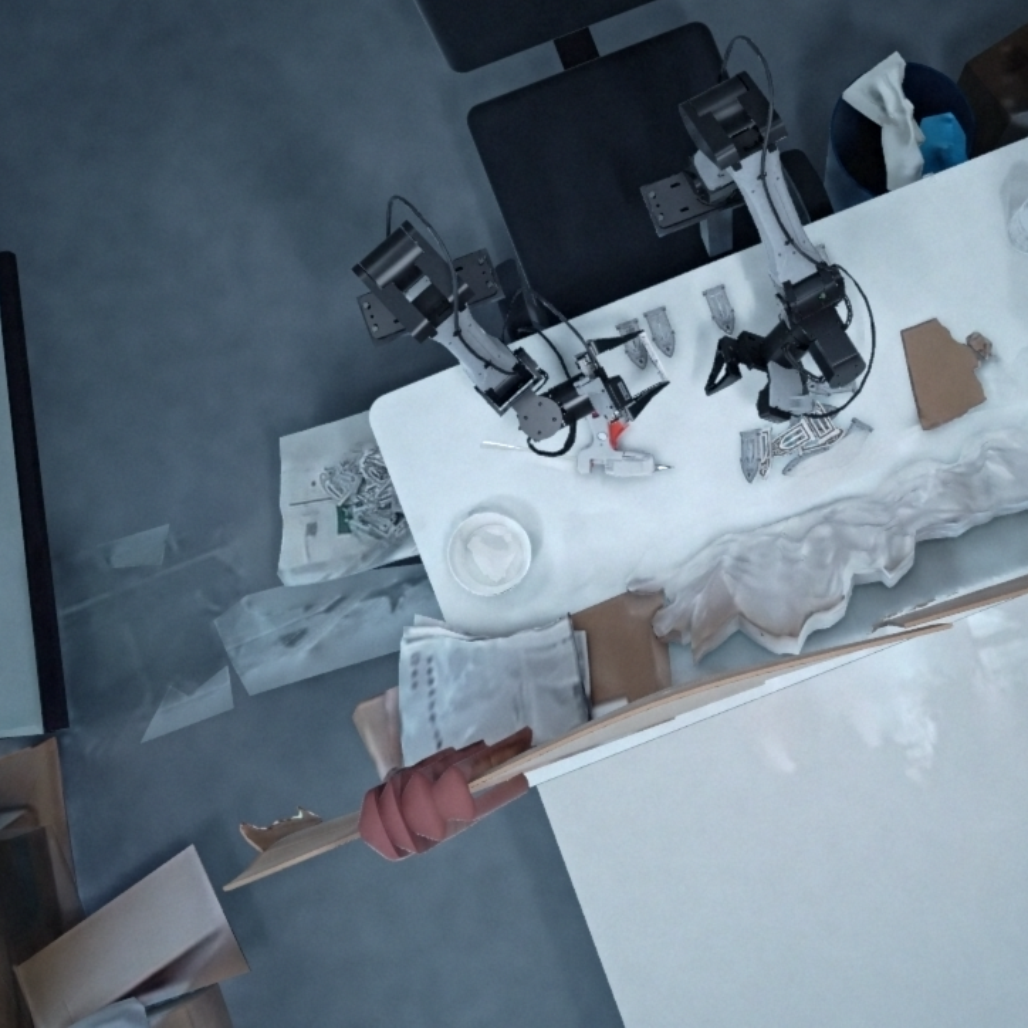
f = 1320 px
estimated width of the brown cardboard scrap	0.11 m
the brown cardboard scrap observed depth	1.97 m
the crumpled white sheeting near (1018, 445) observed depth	1.93 m
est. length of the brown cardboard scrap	0.15 m
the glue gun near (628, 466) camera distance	1.95 m
